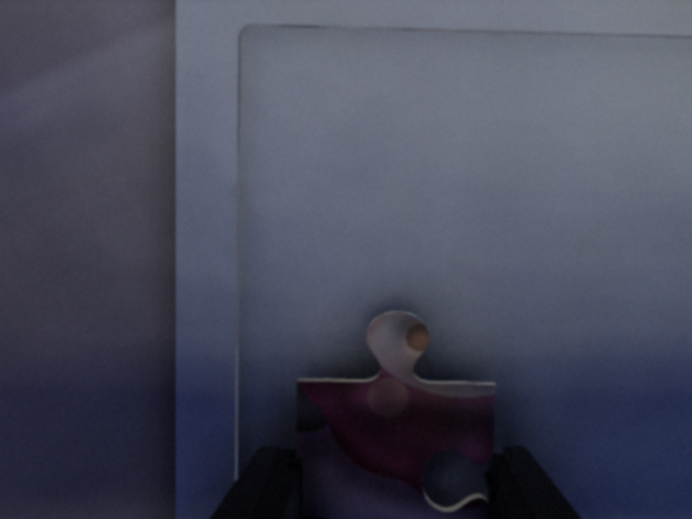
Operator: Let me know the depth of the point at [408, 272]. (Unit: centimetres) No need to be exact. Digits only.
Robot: 11
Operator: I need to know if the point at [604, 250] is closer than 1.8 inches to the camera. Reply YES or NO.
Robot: NO.
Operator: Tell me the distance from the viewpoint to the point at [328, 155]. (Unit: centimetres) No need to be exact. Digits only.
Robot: 11
